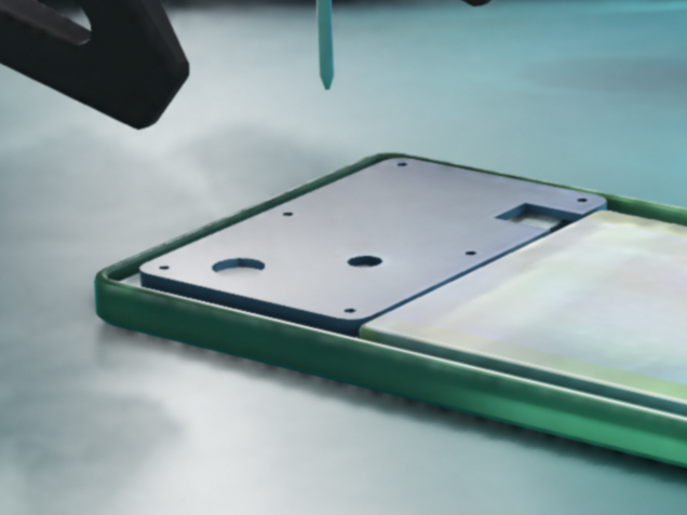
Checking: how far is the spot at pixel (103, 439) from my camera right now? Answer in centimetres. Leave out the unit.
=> 51.6
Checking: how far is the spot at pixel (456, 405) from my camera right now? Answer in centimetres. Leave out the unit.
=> 51.9
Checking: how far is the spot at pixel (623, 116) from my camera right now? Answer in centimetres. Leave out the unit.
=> 66.0
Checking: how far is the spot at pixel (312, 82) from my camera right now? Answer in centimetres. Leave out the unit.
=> 68.8
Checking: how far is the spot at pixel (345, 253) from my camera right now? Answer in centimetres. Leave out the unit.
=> 56.3
